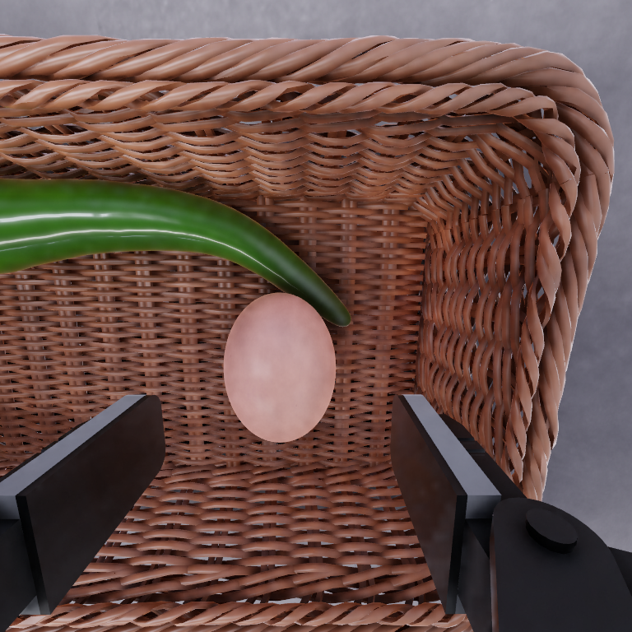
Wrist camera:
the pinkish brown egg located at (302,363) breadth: 0.040 m
